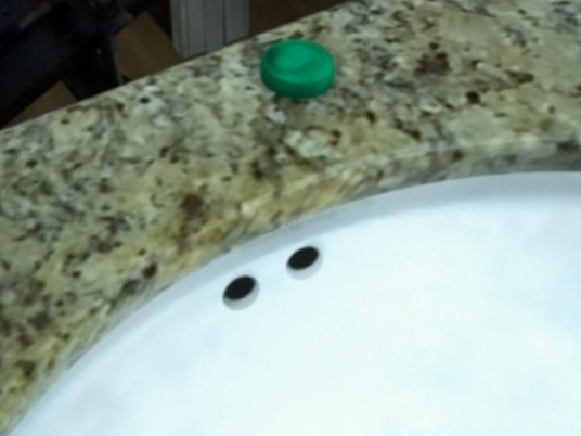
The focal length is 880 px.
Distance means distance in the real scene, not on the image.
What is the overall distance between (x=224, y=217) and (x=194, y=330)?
0.06 m

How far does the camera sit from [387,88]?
1.249 ft

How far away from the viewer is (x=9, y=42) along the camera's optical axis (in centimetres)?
56.9

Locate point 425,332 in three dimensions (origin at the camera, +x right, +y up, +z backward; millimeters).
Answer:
(60, -52, -407)

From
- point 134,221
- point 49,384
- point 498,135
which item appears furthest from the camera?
point 498,135

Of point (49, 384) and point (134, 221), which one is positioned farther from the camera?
point (134, 221)

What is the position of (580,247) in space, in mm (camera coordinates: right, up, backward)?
(130, -13, -413)

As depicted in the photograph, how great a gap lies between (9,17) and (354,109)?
0.993 feet

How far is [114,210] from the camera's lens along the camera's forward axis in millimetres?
329

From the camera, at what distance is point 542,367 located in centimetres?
41.3

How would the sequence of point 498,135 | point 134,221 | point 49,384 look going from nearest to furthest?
point 49,384 < point 134,221 < point 498,135

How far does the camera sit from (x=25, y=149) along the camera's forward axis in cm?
34.7

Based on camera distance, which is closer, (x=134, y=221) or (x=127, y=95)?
(x=134, y=221)

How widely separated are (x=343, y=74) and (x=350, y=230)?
68 millimetres

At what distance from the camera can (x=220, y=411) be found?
0.37 m

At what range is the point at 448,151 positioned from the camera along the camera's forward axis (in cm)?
36.0

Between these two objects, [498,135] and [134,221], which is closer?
[134,221]

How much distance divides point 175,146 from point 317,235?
7.5 cm

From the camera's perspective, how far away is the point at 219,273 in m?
0.36

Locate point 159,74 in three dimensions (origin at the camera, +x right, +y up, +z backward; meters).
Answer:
(-0.057, 0.063, -0.381)

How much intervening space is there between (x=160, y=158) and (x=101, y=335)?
78 mm

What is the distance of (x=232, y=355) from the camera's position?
37.5 centimetres

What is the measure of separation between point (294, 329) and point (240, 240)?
6.7 cm
